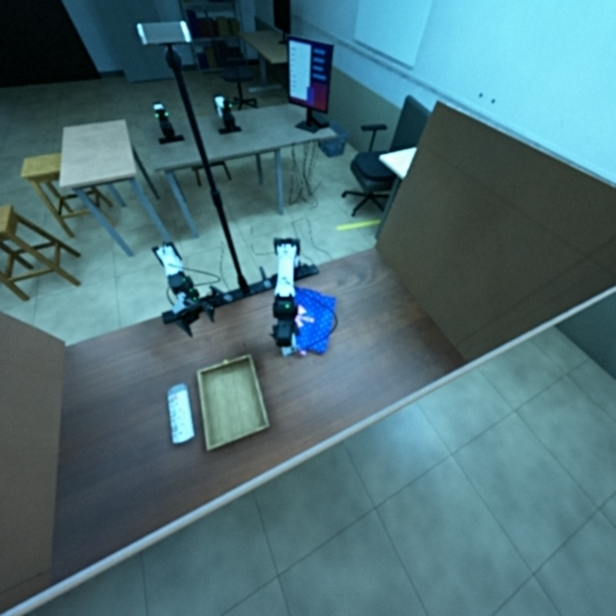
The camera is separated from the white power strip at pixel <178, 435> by 853mm.
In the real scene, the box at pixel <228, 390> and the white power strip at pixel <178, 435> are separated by 219mm, point to point.
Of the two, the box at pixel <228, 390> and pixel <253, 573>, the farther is pixel <253, 573>.
